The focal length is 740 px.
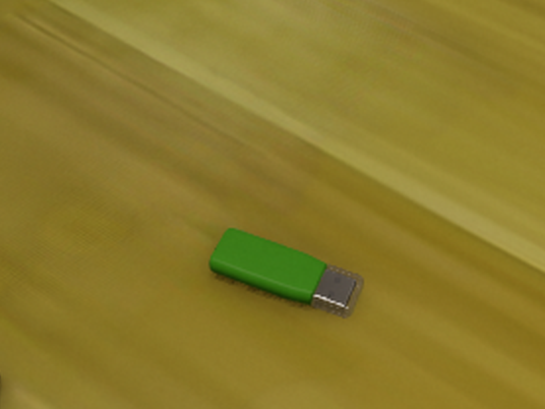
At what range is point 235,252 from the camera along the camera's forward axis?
0.262 meters

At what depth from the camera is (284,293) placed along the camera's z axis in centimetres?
25.4

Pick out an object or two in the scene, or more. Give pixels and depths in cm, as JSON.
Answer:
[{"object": "green usb drive", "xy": [250, 268], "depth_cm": 25.8}]

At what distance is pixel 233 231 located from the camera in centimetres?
26.8

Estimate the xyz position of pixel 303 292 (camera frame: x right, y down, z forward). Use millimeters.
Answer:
(11, 31, 252)

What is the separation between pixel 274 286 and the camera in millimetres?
254

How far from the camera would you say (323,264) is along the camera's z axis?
259 mm

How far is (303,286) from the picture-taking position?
253mm

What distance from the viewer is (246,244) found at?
264 millimetres

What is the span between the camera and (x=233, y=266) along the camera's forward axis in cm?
25.9
